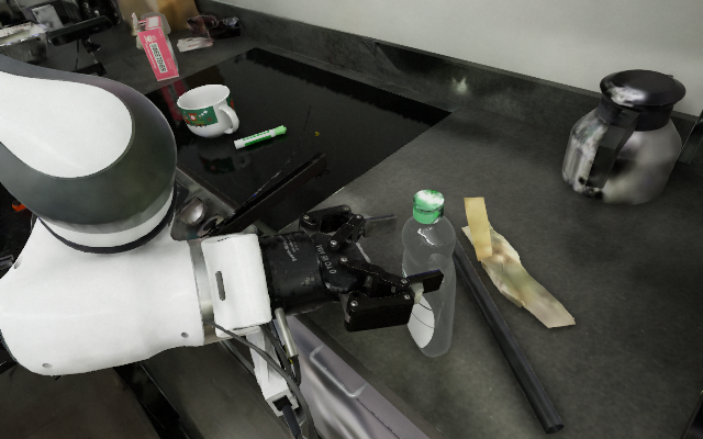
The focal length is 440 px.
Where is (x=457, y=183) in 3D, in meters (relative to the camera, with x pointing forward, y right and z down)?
(0.817, 0.196, -0.066)

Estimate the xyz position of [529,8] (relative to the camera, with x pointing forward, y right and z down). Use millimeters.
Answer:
(836, 338, -401)

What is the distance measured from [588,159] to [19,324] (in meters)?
0.756

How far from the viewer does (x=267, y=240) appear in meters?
0.380

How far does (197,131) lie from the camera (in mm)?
1019

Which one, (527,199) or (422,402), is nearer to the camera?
(422,402)

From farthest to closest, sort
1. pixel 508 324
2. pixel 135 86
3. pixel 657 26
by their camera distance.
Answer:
pixel 135 86
pixel 657 26
pixel 508 324

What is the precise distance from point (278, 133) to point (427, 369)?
0.659 m

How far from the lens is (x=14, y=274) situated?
0.314 metres

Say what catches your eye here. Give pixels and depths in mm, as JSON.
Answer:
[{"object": "dark grey tube", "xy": [515, 357], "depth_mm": 527}, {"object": "steel coffee carafe", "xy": [636, 122], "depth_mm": 655}, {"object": "green marker", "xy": [264, 137], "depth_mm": 1006}, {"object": "pink sweetener box", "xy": [158, 47], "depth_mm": 1308}, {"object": "crumpled yellowish strip", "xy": [503, 262], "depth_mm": 650}]

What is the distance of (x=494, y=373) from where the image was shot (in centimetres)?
53.8

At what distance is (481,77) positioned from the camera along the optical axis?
96.4 centimetres

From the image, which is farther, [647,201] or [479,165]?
[479,165]

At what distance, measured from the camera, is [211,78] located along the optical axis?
1321 mm

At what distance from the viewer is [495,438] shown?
1.584ft

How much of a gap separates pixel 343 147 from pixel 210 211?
0.308 m

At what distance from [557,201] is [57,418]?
1772 mm

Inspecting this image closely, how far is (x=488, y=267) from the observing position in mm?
643
